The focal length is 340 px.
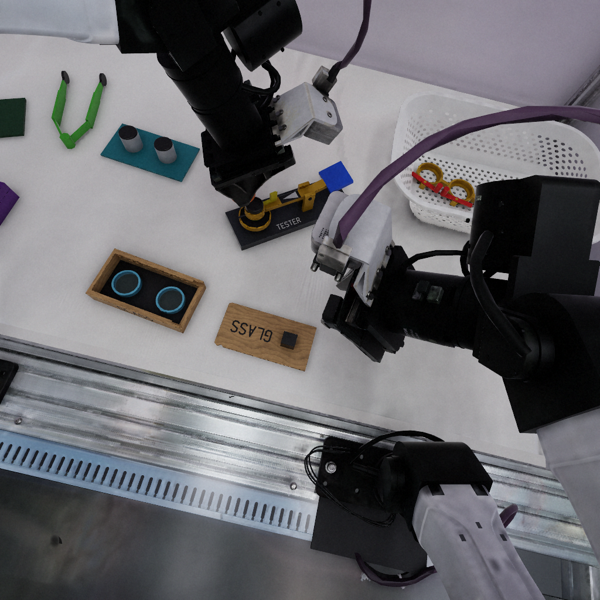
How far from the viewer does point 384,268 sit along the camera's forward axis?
0.28 metres

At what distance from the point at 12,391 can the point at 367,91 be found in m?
0.79

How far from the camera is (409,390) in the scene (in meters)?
0.49

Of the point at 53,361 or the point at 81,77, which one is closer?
the point at 53,361

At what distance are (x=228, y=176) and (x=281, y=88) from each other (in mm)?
404

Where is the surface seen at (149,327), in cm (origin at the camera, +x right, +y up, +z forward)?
(-21.4, -4.0, 49.2)

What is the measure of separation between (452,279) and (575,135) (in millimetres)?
542

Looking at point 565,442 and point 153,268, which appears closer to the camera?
point 565,442

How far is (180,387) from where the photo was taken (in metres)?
0.48

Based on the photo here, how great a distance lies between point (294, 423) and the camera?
463mm

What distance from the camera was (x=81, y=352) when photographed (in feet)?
1.55

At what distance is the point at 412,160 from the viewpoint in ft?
0.60

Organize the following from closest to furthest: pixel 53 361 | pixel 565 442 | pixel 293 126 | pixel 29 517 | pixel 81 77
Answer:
pixel 565 442 → pixel 293 126 → pixel 29 517 → pixel 53 361 → pixel 81 77

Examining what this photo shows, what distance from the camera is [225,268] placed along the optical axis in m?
0.54

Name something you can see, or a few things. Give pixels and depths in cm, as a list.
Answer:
- lorgnette [439, 174]: 62.7 cm
- wooden box [120, 262]: 51.7 cm
- peg block [169, 159]: 58.1 cm
- pebble tester [268, 216]: 54.0 cm
- sliding lid [268, 337]: 49.8 cm

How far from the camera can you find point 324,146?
640mm

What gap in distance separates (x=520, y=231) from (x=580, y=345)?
3.51 inches

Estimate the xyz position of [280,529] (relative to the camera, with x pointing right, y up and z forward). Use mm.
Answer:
(-23, -277, 416)
